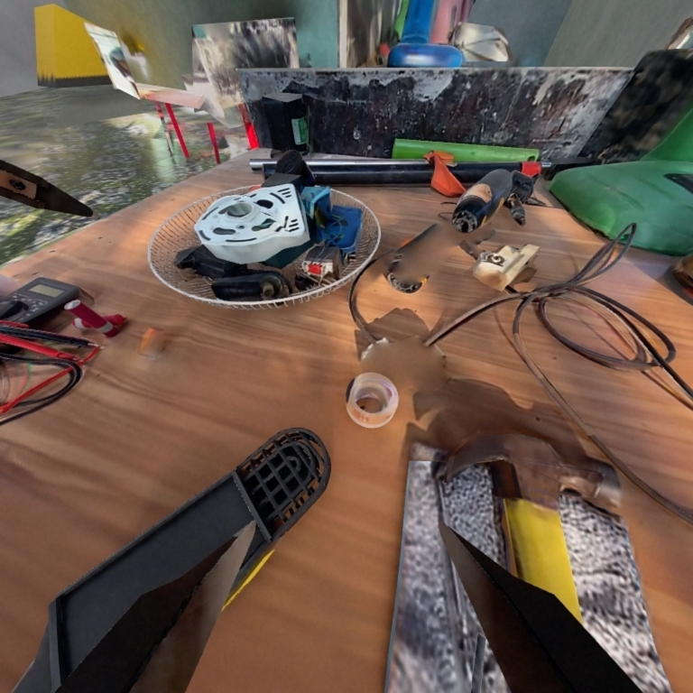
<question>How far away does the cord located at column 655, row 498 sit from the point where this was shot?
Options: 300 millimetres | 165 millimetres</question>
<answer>165 millimetres</answer>
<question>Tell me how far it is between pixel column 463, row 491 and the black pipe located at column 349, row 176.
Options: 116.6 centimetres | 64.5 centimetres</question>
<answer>64.5 centimetres</answer>
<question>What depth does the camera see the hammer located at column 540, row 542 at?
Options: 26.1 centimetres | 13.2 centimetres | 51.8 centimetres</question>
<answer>13.2 centimetres</answer>
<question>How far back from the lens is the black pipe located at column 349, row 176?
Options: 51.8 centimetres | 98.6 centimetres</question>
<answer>51.8 centimetres</answer>
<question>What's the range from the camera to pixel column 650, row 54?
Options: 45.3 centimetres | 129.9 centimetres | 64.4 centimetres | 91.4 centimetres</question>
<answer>45.3 centimetres</answer>
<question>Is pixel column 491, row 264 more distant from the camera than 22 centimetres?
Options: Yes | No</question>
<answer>Yes</answer>
